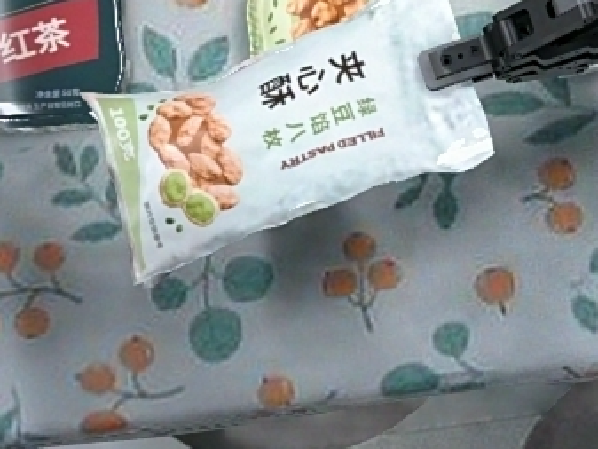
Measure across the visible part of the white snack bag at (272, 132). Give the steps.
Real span ≈ 17.7 cm
Edge pixels: (115, 190), (424, 78)
Span in the image = sqrt((424 - 115)^2 + (190 - 78)^2) = 329 px
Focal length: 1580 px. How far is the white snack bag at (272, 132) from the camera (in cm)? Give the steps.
Distance from the camera = focal length * real span / span in the image = 1580 * 17.7 / 329 = 85.0 cm
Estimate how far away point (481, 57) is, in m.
0.854
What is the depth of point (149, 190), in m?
0.846
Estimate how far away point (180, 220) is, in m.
0.848
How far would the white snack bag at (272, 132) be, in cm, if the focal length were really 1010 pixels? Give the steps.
Distance from the camera = focal length * real span / span in the image = 1010 * 17.7 / 329 = 54.3 cm
